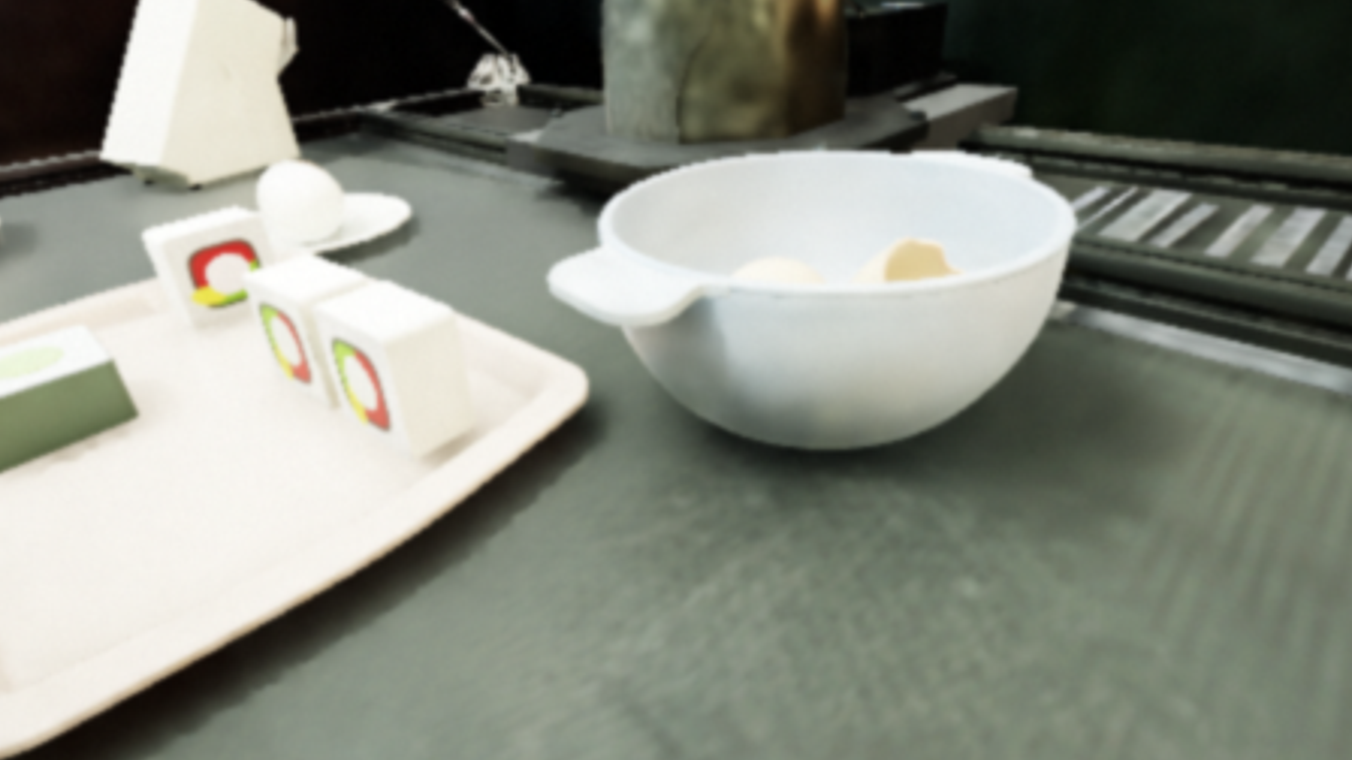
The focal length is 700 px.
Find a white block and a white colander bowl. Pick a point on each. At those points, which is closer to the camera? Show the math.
White block: at (405, 360), depth ≈ 17.1 cm
White colander bowl: at (740, 348), depth ≈ 15.0 cm
Comparison: 15.0 < 17.1
Closer to the camera: white colander bowl
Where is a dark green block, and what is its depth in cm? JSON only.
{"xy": [55, 408], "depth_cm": 19.5}
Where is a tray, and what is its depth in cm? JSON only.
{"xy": [7, 568], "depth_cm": 15.8}
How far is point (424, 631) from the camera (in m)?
0.138
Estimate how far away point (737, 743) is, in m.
0.114
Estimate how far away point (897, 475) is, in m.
0.170
